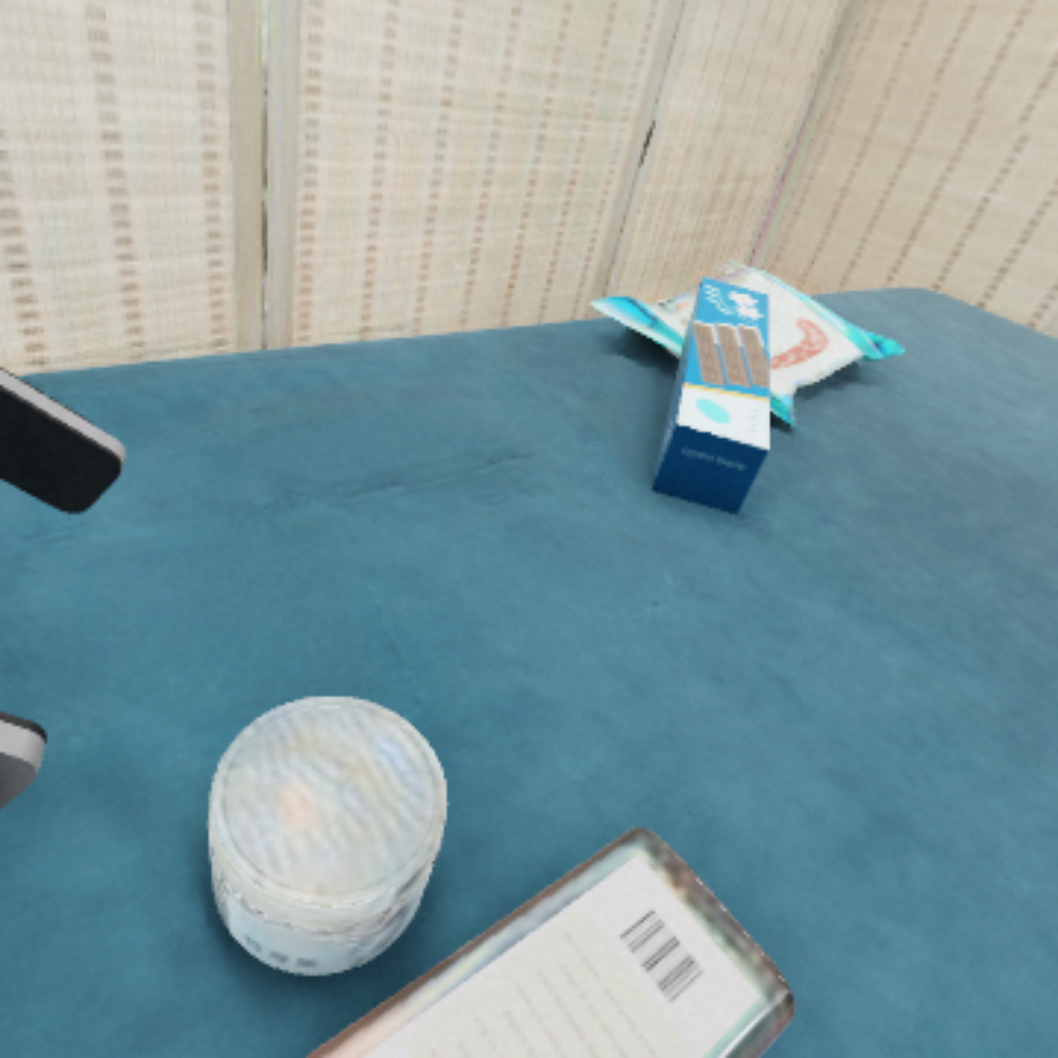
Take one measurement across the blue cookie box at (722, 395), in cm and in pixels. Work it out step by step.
Real size ≈ 5.5 cm
Edges: (673, 385), (769, 406)
Size in the image = √((769 - 673)² + (406 - 385)²) = 98 px
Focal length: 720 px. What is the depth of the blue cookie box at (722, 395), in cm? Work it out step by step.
Distance = focal length × real size / size in the image = 720 × 5.5 / 98 = 40.4 cm
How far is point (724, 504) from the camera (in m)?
0.398
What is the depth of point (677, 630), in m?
0.315
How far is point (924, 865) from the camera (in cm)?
24.2
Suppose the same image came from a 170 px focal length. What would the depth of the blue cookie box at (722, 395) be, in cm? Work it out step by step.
Distance = focal length × real size / size in the image = 170 × 5.5 / 98 = 9.5 cm
